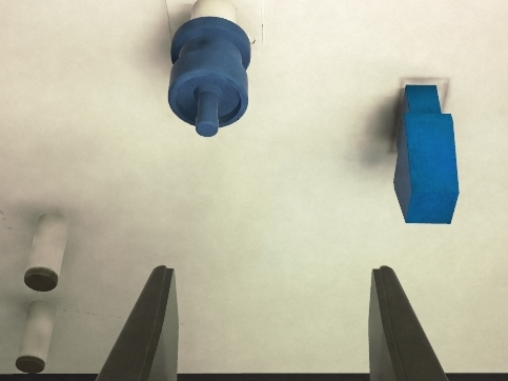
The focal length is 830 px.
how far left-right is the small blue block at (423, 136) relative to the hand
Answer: 2.9 cm to the right
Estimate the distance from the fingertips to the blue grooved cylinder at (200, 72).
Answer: 3.8 cm
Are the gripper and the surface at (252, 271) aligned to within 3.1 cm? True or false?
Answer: False
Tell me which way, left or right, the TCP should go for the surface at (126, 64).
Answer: Left
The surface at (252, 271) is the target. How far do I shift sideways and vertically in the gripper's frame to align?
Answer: 0.6 cm to the left and 5.3 cm down
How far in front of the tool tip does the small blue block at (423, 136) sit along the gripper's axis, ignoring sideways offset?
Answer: 4.3 cm
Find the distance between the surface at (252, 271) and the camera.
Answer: 21.8 cm
